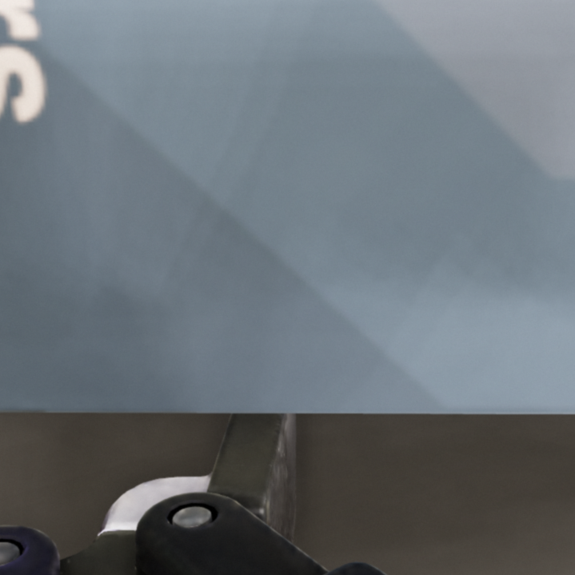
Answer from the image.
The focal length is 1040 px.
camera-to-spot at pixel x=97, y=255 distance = 11.0 cm
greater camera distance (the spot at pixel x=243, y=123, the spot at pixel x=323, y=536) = the spot at pixel x=323, y=536
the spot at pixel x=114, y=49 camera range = 10.1 cm
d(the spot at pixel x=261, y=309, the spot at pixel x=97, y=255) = 1.8 cm
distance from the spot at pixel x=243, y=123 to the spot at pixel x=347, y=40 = 1.3 cm
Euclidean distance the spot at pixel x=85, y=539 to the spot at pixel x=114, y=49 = 10.6 cm
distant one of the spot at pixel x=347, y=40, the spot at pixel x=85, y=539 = the spot at pixel x=85, y=539
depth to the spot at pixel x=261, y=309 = 11.1 cm
